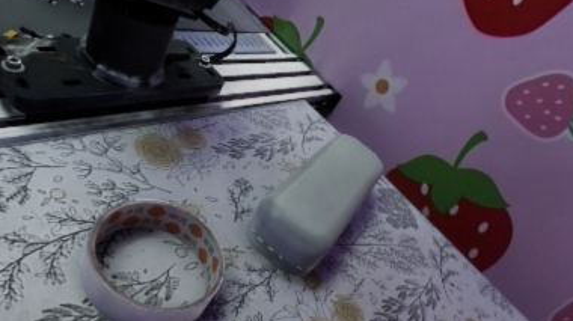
* **the pale container physical width:** 6 centimetres
